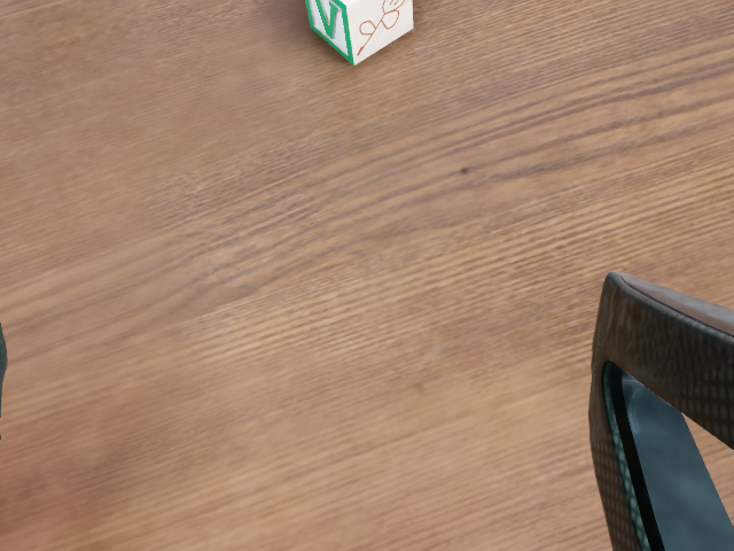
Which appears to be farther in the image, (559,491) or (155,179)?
(155,179)

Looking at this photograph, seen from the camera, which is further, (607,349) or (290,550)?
(290,550)

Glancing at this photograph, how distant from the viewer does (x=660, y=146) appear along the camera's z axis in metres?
0.261

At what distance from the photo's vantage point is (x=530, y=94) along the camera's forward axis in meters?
0.277

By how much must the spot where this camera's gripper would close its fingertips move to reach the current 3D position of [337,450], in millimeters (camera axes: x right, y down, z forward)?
(2, 44, 120)

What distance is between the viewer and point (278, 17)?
1.016ft

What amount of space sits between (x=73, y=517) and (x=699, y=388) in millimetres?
195

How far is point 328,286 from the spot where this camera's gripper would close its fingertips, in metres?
0.147

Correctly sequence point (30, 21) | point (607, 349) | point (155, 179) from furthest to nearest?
point (30, 21) > point (155, 179) > point (607, 349)

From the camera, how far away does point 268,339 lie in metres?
0.238

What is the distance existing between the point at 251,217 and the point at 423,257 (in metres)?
0.061

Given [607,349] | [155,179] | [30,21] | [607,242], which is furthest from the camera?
[30,21]

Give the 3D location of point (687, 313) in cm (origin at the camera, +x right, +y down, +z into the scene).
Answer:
(3.1, 0.4, 7.4)

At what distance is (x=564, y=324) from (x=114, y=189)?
0.535 ft

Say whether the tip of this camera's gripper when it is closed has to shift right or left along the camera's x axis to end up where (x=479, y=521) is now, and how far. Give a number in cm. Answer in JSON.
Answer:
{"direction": "right", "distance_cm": 4.0}

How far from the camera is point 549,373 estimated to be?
0.735ft

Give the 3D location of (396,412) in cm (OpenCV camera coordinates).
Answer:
(0.9, 4.0, 22.2)

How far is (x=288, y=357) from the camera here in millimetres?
234

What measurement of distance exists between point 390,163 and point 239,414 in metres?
0.102

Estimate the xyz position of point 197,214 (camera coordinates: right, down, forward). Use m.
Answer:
(-0.059, -0.021, 0.264)

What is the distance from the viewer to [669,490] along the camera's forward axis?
0.271 ft

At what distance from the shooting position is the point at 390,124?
27.6 cm

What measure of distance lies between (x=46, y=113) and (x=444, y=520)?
214 millimetres

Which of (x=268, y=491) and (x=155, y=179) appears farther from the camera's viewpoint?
(x=155, y=179)

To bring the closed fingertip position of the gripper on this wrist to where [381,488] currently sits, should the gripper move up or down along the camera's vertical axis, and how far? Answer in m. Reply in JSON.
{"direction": "down", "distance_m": 0.054}

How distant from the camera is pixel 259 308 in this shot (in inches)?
9.59

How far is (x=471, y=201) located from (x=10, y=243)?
0.527 feet
